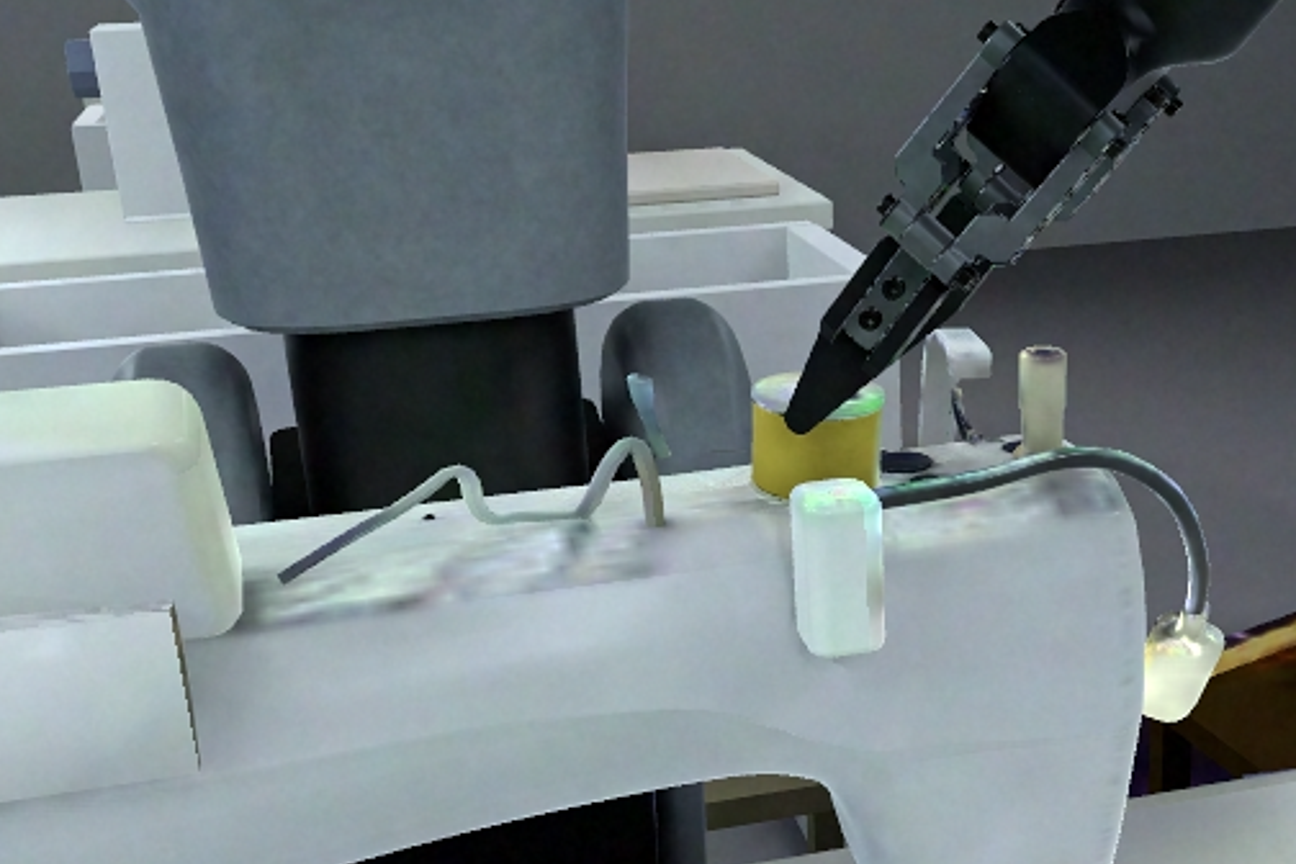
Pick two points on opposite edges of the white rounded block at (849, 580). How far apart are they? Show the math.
Physical size ≈ 4.7 cm
Edge pixels: (849, 478), (849, 655)
Size in pixels = 655 − 478 = 177 px
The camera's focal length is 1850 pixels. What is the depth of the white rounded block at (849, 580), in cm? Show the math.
Distance = focal length × physical size ÷ size in pixels = 1850 × 4.7 ÷ 177 = 49.1 cm
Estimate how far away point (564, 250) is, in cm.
75.5
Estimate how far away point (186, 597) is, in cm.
44.5
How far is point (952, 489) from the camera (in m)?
0.503
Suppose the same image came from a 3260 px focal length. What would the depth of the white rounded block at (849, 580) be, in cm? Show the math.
Distance = focal length × physical size ÷ size in pixels = 3260 × 4.7 ÷ 177 = 86.6 cm
